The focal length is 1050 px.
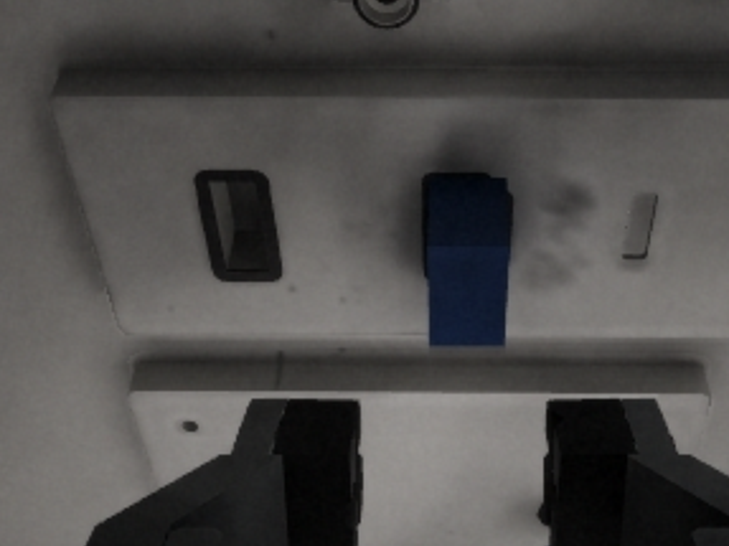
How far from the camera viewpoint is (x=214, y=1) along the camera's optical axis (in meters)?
0.153

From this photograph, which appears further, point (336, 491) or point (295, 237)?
point (295, 237)

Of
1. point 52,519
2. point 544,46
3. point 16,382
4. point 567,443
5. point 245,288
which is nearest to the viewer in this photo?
point 567,443

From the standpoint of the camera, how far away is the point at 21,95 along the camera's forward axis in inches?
6.56

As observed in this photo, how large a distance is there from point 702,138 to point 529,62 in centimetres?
2.8

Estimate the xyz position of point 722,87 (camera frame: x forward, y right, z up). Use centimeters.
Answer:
(15.0, 5.2, 2.7)

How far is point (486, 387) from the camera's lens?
196mm

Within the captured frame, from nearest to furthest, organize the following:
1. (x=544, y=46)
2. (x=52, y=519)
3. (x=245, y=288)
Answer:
1. (x=544, y=46)
2. (x=245, y=288)
3. (x=52, y=519)

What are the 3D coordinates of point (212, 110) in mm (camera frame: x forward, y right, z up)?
(156, -22, 24)

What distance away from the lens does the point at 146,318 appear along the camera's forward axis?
0.187 m

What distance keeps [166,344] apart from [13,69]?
6.2 cm

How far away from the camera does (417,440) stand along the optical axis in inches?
8.12

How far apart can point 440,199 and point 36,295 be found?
0.273 feet

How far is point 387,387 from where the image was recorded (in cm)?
19.8

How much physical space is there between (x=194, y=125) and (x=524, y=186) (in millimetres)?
51

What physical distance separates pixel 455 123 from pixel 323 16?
0.97 inches

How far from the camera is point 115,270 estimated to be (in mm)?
179

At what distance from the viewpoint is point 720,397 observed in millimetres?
206

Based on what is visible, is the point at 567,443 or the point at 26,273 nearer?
the point at 567,443

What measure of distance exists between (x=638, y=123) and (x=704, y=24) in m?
0.017

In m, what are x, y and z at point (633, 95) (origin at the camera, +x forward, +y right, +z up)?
(0.150, 0.039, 0.026)

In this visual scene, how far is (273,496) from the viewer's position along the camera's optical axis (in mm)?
126

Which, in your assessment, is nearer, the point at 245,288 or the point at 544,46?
the point at 544,46
